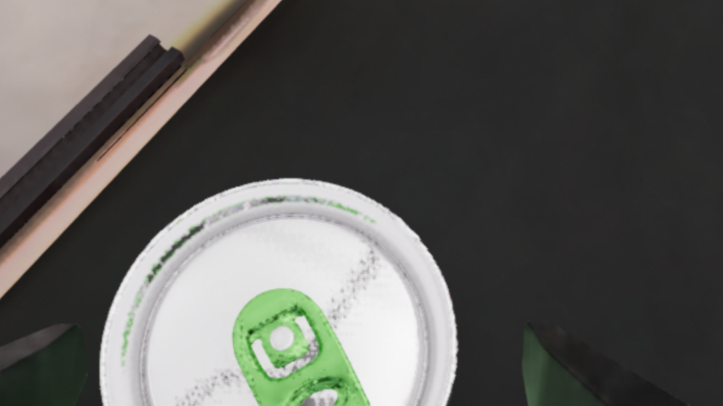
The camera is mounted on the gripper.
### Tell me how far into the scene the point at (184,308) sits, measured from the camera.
Approx. 9.3 cm

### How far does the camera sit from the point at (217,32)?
Approx. 29.6 cm

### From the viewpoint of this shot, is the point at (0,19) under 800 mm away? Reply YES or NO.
NO

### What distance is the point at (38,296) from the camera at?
Approx. 23.3 cm

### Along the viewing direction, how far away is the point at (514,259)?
Approx. 23.5 cm

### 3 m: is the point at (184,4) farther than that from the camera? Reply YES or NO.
NO

